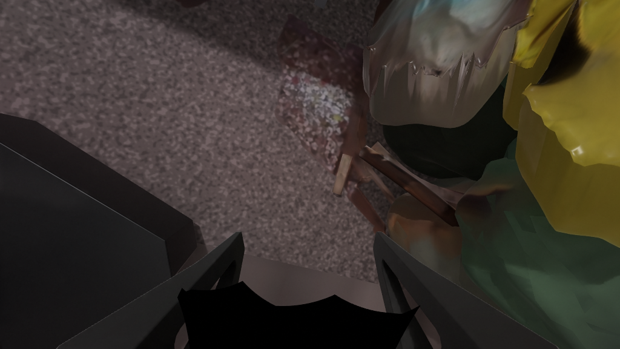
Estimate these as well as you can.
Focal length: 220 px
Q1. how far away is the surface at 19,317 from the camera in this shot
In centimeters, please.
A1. 43.5 centimeters

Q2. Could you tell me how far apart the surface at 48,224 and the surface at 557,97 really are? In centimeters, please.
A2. 82.8 centimeters

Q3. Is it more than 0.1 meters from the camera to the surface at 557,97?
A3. Yes

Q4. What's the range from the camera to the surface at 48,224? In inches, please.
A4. 17.4 inches

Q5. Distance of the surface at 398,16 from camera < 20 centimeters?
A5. No

